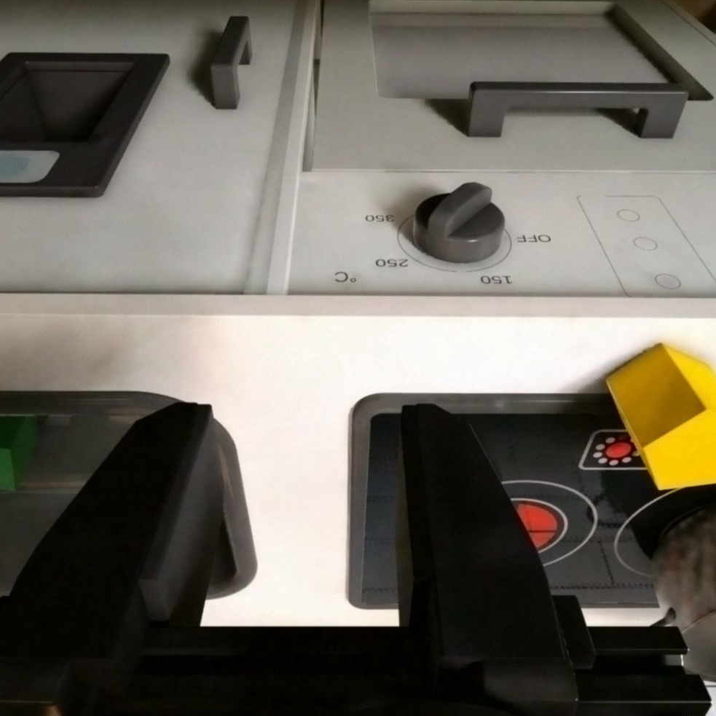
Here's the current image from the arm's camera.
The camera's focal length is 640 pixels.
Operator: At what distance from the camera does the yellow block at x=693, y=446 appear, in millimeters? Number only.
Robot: 224
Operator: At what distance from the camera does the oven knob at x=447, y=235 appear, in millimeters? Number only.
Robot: 266
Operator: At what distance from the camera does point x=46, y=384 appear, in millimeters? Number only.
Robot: 257
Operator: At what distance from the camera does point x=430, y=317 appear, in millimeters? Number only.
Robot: 236
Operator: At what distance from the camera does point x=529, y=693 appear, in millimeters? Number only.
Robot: 67
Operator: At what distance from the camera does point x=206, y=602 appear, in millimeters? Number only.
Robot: 393
